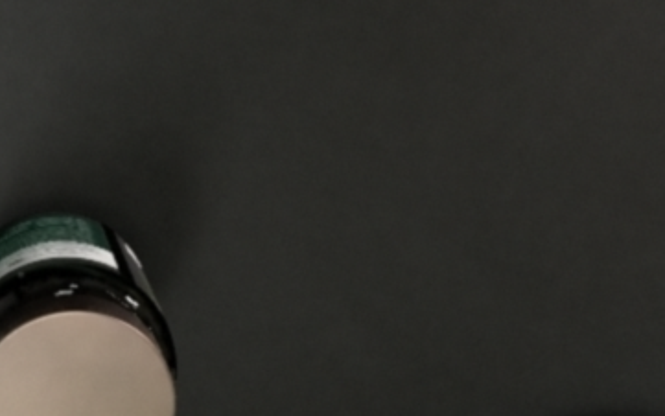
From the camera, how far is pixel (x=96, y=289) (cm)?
34.7 cm
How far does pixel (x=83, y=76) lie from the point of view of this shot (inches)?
16.8 in
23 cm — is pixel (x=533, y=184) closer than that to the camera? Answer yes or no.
no
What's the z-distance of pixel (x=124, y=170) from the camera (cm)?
43.5 cm
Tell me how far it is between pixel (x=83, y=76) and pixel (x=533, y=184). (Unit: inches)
6.8 in
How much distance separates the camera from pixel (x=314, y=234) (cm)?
45.8 cm
